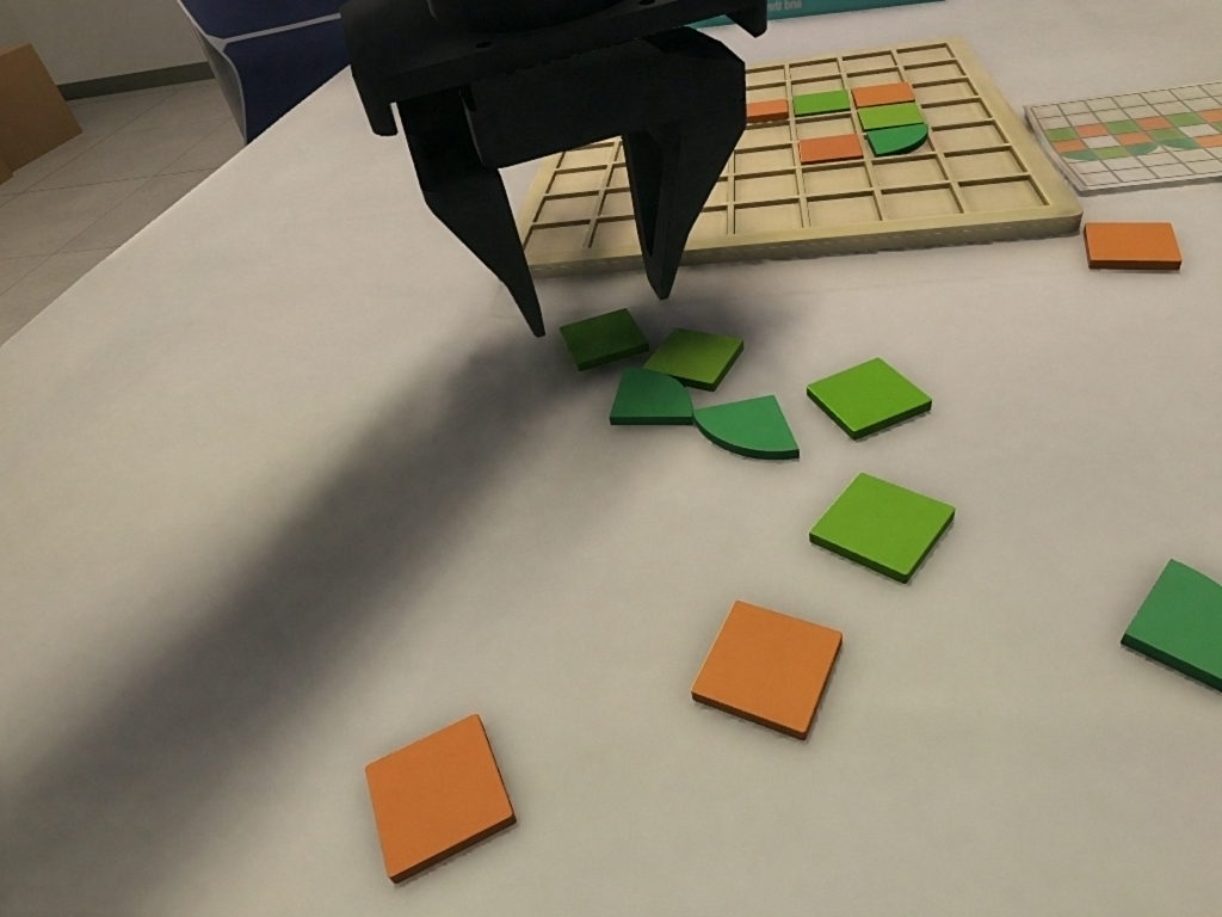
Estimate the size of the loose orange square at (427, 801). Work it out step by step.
Real span: about 2.6 cm
Edges: (377, 826), (498, 768)
Span in the image = sqrt((498 - 377)^2 + (826 - 768)^2) = 134 px
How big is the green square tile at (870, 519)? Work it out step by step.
Real span: about 2.6 cm
Edges: (833, 502), (933, 547)
Span in the image = sqrt((933 - 833)^2 + (547 - 502)^2) = 110 px
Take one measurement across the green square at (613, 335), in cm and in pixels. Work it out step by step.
Real span: about 2.6 cm
Edges: (568, 349), (639, 328)
Span in the image = sqrt((639 - 568)^2 + (349 - 328)^2) = 74 px
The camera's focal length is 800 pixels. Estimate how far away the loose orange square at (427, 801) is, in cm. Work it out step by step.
Depth = focal length * real span / span in the image = 800 * 2.6 / 134 = 15.5 cm
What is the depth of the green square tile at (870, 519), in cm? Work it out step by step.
Depth = focal length * real span / span in the image = 800 * 2.6 / 110 = 18.9 cm
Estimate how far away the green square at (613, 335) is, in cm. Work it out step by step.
Depth = focal length * real span / span in the image = 800 * 2.6 / 74 = 28.1 cm
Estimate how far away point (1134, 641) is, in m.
0.165
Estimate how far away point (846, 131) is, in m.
0.378
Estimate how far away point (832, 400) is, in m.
0.236
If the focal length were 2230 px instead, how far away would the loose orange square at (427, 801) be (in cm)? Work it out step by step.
Depth = focal length * real span / span in the image = 2230 * 2.6 / 134 = 43.3 cm
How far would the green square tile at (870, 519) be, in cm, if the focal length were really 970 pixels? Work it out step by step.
Depth = focal length * real span / span in the image = 970 * 2.6 / 110 = 22.9 cm
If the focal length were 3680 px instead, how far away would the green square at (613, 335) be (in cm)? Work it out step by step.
Depth = focal length * real span / span in the image = 3680 * 2.6 / 74 = 129.3 cm
